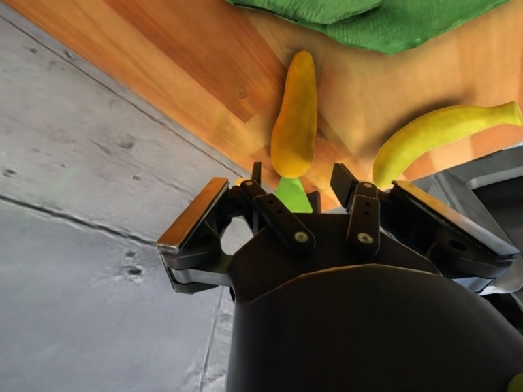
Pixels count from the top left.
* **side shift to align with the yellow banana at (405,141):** right by 4 inches
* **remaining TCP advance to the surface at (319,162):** 2 inches
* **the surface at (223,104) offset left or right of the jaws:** left by 3 inches
